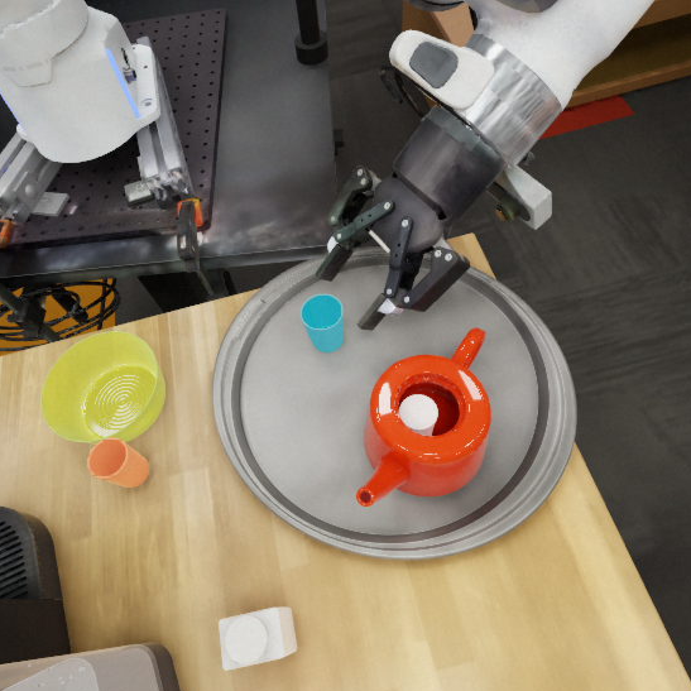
Question: Which of these two is further from the camera: the orange cup seen at [108, 451], the red teapot seen at [436, 473]?
Answer: orange cup

Question: Which of the spot at [561, 476] and the yellow bowl seen at [129, 375] is the camera farther from?
Answer: yellow bowl seen at [129, 375]

Question: Judging from the image, how far is the blue cup seen at [321, 307] from the red teapot seen at [436, 473] (inches)? Digits only.
Answer: 8.1

Question: Let me know whether the blue cup seen at [321, 307] is farther from the camera than 30 in. (yes/no)
Answer: No.

Question: The spot at [423, 239] is how far from the camera (inches)? Digits only.
Answer: 15.9

Question: how far between the orange cup seen at [108, 451] and the spot at [272, 518]
(in inches) Digits only.
Answer: 6.6

Question: distance camera the spot at [369, 110]
(in inches) Digits only.
Answer: 72.7

Question: What's the 3D distance the spot at [503, 618] to the spot at [102, 536] (inches)? Digits only.
Answer: 14.2

